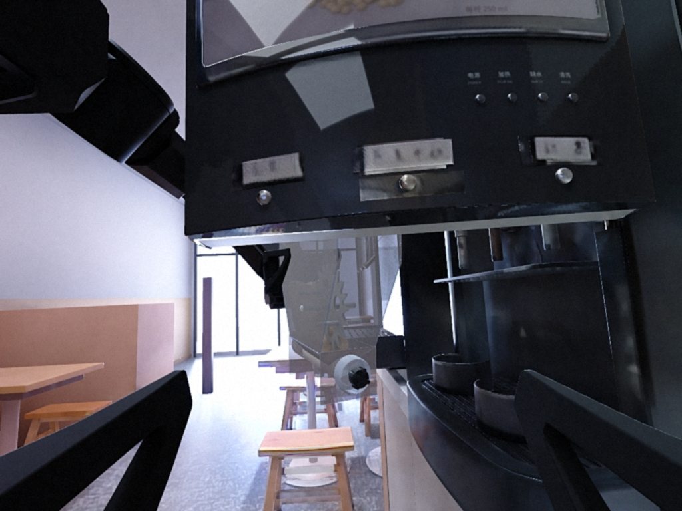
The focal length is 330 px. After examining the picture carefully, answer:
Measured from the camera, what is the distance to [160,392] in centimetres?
8.5

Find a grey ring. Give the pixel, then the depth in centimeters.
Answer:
(451,372), 40.8 centimeters

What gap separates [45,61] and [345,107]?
26.4 cm

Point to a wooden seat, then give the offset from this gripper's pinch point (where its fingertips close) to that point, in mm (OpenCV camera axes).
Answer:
[284,448], offset (-266, 860, 1452)

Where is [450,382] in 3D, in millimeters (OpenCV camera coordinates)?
(134, 156, 408)

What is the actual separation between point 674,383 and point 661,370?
11 millimetres

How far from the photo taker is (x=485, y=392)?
292mm

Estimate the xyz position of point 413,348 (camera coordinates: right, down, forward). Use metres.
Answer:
(0.146, 0.187, 0.666)

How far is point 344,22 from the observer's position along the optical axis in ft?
0.614

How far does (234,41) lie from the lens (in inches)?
8.04

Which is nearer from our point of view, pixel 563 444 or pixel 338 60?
pixel 563 444

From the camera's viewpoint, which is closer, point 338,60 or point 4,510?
point 4,510

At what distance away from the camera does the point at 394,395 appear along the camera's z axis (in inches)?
28.34

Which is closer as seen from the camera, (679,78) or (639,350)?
(639,350)

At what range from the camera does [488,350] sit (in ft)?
1.655

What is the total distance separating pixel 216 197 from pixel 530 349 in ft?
1.311

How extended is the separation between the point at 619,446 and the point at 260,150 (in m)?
0.190

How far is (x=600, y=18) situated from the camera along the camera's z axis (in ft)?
0.616

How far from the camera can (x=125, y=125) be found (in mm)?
390
